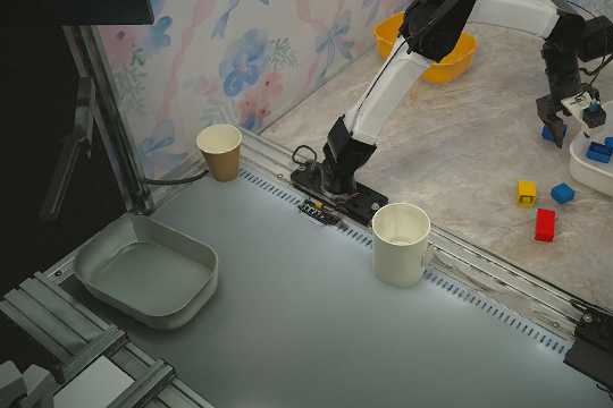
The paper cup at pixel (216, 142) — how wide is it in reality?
about 0.07 meters
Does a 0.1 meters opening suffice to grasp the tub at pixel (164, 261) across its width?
nope
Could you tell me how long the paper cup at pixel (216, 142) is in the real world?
about 0.11 meters
